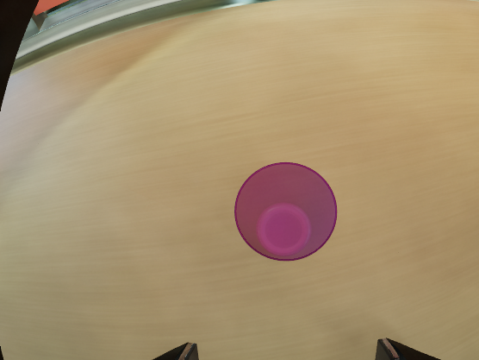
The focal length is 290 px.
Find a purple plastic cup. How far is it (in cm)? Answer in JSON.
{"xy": [277, 195], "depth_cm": 27.3}
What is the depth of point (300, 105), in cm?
35.1
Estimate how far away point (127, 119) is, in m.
0.345
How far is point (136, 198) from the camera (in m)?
0.296
